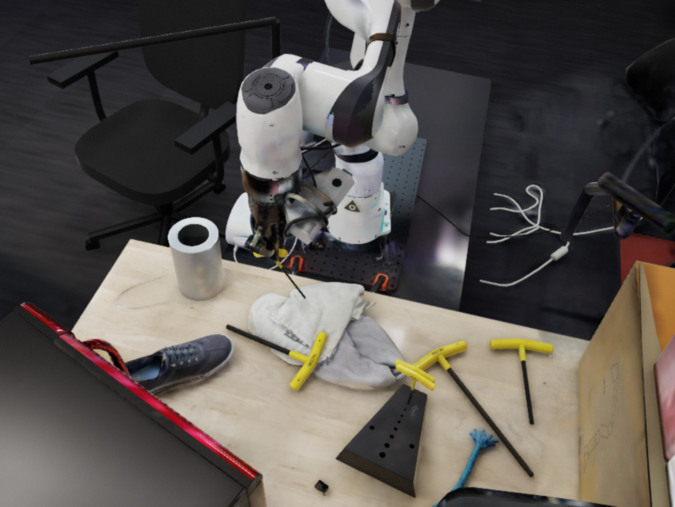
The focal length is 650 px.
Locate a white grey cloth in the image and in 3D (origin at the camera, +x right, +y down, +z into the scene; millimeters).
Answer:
(282, 327), at (-112, 150, 1307)

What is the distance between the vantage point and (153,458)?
851mm

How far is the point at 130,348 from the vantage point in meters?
1.295

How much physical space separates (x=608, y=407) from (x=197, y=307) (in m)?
0.818

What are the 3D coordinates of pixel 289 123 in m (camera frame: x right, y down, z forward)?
(-0.062, -0.165, 0.822)

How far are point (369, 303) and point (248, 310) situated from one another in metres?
0.256

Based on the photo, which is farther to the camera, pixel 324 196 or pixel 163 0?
pixel 163 0

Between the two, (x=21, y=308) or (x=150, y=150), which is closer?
(x=21, y=308)

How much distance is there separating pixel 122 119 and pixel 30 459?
1.800 metres

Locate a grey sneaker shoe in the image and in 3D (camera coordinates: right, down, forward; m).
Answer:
(163,367), at (-0.321, 0.209, 1.188)

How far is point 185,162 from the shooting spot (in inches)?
89.81

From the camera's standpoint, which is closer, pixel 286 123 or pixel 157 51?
pixel 286 123

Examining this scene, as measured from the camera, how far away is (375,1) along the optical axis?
37.38 inches

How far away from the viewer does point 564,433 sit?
1217 millimetres

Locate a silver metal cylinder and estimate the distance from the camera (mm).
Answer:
(202, 271), 1317 mm

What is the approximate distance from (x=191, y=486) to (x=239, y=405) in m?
0.397

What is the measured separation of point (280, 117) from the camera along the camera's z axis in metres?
0.808

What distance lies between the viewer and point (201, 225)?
4.349 feet

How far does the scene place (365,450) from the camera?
1126 mm

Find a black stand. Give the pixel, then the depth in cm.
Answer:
(392, 447), 113.7 cm

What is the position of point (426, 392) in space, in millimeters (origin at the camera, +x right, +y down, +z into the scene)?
(173, 271, 1262)
